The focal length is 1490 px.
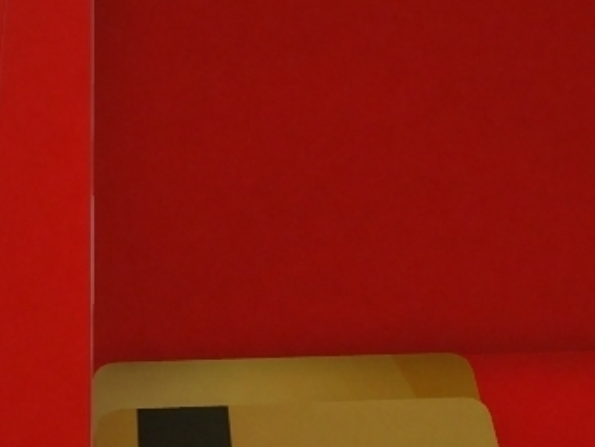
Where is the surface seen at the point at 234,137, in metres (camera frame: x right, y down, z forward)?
(-0.008, -0.011, 0.184)

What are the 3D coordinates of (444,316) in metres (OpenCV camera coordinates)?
(0.021, 0.013, 0.211)

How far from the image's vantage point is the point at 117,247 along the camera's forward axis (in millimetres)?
195

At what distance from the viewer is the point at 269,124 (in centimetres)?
18.3

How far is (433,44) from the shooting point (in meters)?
0.177

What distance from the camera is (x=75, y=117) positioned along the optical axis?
0.130 m

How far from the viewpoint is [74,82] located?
134 mm

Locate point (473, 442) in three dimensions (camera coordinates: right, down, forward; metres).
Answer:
(0.024, 0.030, 0.203)

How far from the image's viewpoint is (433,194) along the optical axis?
195 mm

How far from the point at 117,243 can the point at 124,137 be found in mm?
18

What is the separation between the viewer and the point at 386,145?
7.39 inches

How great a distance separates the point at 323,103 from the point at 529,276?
45 millimetres

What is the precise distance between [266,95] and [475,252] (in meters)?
0.041

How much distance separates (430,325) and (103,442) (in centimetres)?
4.9

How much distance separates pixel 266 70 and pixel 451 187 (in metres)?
0.032

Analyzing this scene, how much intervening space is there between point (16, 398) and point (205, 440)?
0.306ft

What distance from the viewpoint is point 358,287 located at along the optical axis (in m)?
0.205

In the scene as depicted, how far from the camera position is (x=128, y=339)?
208 mm
